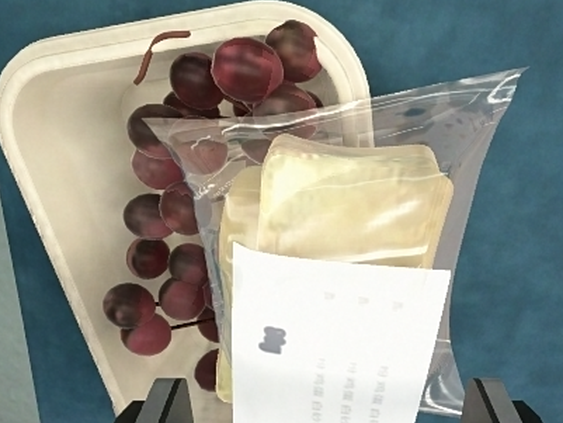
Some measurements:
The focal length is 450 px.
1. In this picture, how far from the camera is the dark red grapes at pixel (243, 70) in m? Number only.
0.120
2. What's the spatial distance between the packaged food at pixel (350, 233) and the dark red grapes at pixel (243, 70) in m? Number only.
0.051
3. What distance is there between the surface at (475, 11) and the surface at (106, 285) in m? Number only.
0.182
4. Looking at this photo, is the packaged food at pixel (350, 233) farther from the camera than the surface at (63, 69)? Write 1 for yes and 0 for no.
0
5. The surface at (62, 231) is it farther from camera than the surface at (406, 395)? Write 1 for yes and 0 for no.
1
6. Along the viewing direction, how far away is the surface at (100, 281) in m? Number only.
0.193
